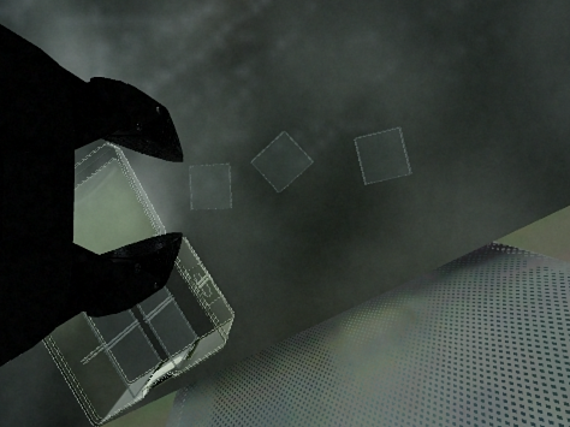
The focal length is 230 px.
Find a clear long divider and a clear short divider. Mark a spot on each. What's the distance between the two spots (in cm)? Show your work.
Clear long divider: at (114, 340), depth ≈ 23.1 cm
Clear short divider: at (214, 183), depth ≈ 25.6 cm
Difference across the image ≈ 19.0 cm
Depth difference = 25.6 - 23.1 = 2.5 cm
Total distance = √(difference across the image² + depth difference²) = √(19.0² + 2.5²) = 19.2 cm
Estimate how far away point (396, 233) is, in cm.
23.8
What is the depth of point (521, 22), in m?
0.225
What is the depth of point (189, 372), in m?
0.261
